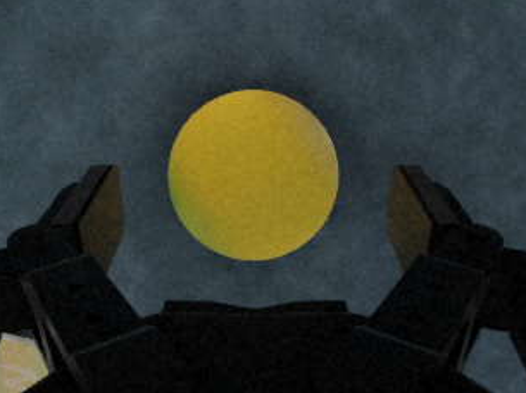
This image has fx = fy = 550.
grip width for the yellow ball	4.8 cm
